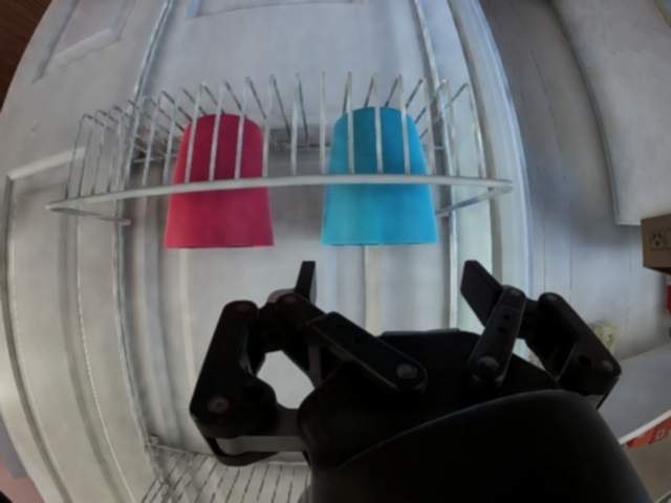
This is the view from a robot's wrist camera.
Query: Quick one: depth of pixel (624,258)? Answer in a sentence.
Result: Relative to the camera, pixel (624,258) sits at a depth of 20.5 inches.
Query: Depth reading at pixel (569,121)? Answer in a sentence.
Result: Seen from the camera, pixel (569,121) lies at a depth of 21.4 inches.
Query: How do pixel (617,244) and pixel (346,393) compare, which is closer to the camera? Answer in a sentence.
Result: Of pixel (617,244) and pixel (346,393), the shallower in depth is pixel (346,393).
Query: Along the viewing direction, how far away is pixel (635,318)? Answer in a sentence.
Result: The estimated depth of pixel (635,318) from the camera is 20.1 inches.
